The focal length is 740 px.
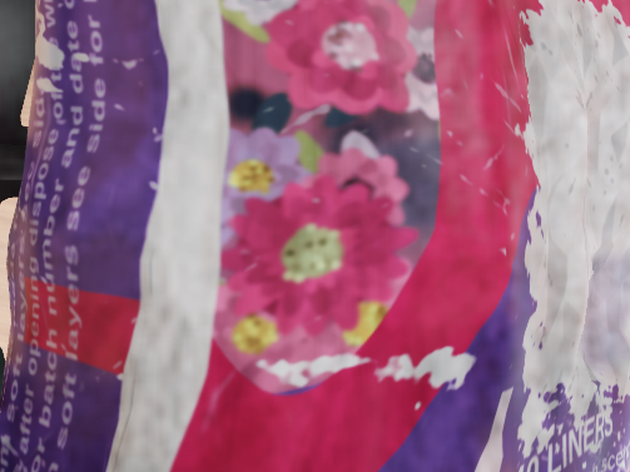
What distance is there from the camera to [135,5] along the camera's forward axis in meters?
0.073

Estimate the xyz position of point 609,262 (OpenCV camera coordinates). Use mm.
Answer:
(44, 4, 108)

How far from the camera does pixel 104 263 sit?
0.073 meters

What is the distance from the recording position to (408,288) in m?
0.070

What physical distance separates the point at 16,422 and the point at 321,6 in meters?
0.051

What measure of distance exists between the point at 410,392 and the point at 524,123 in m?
0.032

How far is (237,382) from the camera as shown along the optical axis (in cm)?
6.9

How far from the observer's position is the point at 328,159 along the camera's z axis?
0.070m

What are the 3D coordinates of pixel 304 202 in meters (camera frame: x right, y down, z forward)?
(-0.001, -0.003, 0.070)

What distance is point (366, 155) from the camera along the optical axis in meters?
0.070

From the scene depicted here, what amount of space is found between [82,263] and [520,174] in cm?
4.5

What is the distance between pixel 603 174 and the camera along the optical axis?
0.347 ft

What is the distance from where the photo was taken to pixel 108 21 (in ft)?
0.246

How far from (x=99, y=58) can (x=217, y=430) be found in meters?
0.038

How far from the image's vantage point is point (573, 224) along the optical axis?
0.090m

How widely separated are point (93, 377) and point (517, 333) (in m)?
0.043

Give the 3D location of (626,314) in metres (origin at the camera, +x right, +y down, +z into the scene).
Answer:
(0.048, 0.012, 0.112)
